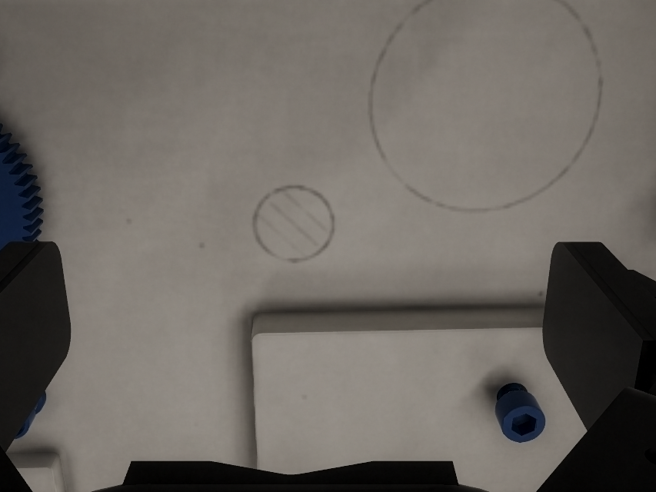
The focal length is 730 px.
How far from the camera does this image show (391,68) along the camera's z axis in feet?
0.63

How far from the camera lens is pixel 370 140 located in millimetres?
198

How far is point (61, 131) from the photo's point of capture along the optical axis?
19.4 cm

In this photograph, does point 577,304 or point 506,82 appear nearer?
point 577,304

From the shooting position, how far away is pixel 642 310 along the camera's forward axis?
9.9cm

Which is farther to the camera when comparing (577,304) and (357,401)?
(357,401)

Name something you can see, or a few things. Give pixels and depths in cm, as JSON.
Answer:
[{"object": "small blue cylinder", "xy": [526, 426], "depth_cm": 20.6}]

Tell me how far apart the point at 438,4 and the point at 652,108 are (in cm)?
6.6

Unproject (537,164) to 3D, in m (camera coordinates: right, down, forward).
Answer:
(0.058, -0.023, 0.203)

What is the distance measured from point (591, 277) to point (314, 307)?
0.12 meters

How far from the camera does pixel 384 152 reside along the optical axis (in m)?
0.20

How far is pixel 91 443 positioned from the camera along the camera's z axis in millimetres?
232

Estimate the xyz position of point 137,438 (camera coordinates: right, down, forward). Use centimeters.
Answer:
(-6.1, 6.1, 23.2)

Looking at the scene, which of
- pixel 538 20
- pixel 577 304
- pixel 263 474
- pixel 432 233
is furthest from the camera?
pixel 432 233

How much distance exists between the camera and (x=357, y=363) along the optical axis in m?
0.21

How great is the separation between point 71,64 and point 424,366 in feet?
0.41

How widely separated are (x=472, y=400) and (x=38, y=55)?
0.501 feet

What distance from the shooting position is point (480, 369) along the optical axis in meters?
0.21
